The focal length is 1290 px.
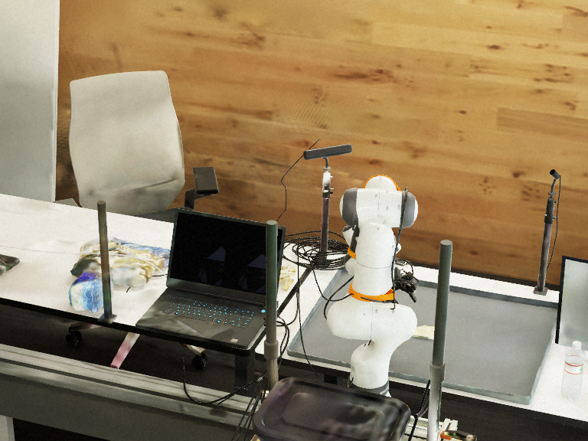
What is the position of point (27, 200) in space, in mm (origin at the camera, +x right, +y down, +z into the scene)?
(-1072, -78, 5199)

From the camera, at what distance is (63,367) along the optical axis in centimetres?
439.7

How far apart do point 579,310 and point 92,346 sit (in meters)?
2.411

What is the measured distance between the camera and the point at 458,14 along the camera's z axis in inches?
226.28

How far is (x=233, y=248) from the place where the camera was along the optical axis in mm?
4460

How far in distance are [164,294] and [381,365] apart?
41.67 inches

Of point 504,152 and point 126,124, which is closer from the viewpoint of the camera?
point 126,124

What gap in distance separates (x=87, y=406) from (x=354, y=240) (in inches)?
46.85

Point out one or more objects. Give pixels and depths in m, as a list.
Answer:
- lumpy packet (83, 290): 4.377 m
- black laptop (209, 246): 4.486 m
- water bottle (575, 370): 3.950 m

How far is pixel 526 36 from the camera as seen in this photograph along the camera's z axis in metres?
5.693

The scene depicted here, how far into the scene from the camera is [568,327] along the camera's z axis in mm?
4057

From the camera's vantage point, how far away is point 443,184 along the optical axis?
612.4 centimetres

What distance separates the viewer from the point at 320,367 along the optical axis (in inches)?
164.29

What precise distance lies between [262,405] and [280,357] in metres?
0.644

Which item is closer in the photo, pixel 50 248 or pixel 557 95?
pixel 50 248

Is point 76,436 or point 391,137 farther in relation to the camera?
point 391,137

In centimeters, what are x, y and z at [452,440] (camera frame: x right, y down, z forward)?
(47.1, 65.2, 383.4)

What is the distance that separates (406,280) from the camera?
13.209 ft
